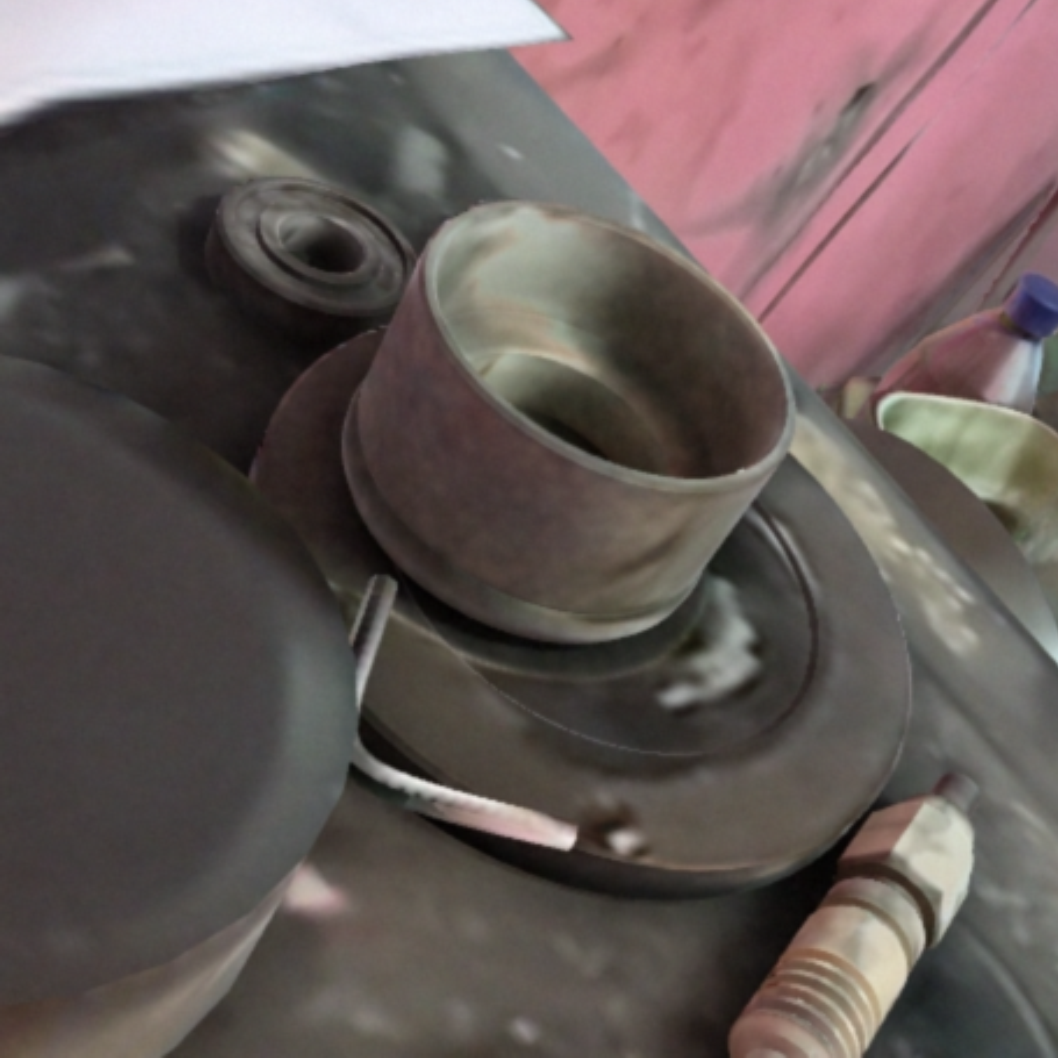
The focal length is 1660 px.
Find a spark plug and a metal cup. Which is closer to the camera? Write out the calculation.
Spark plug: at (917, 889), depth ≈ 17.8 cm
Metal cup: at (640, 384), depth ≈ 20.3 cm
Compare the depths: 17.8 < 20.3
Closer to the camera: spark plug
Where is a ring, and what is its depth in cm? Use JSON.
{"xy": [254, 256], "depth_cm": 20.4}
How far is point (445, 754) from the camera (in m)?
0.166
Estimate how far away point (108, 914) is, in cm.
12.1
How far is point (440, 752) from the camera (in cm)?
16.6
